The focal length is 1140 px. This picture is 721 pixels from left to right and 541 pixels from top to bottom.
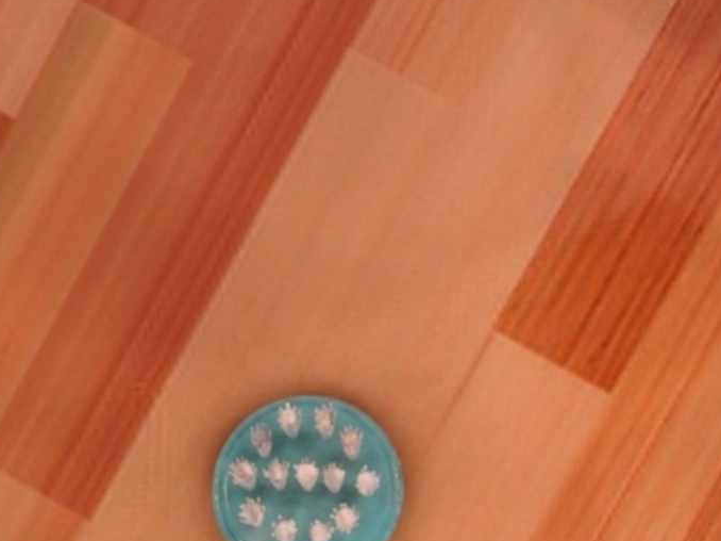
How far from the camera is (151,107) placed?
0.850ft

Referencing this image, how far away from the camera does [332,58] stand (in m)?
0.26

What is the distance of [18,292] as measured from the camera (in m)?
0.26

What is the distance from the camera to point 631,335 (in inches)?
9.98

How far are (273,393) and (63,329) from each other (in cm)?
5.0

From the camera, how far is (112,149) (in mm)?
259

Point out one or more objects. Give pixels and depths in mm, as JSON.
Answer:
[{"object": "brush", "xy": [277, 469], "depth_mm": 230}]

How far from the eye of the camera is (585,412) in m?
0.25

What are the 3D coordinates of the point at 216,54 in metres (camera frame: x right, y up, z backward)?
(-0.032, 0.048, -0.259)

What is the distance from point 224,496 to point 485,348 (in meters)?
0.07

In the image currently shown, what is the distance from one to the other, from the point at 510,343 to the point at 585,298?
19 millimetres

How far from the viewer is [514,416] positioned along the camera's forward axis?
254 mm

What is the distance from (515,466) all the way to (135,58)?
0.12 m

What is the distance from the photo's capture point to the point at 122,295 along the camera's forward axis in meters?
0.26

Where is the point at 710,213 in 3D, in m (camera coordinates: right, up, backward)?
(0.077, 0.012, -0.253)
